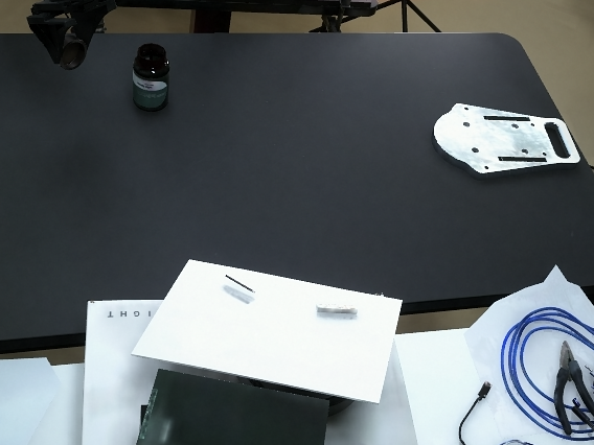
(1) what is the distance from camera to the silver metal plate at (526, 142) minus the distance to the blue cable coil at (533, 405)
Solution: Roughly 0.34 m
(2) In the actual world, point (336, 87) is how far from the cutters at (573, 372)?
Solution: Roughly 0.71 m
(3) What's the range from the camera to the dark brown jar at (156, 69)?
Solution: Roughly 1.54 m
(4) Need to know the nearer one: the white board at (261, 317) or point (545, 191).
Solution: The white board at (261, 317)
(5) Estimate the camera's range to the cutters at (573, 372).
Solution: Roughly 1.37 m
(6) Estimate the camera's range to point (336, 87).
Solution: Roughly 1.73 m
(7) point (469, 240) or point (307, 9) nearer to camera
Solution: Point (469, 240)
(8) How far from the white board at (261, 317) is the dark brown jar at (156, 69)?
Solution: Roughly 0.60 m
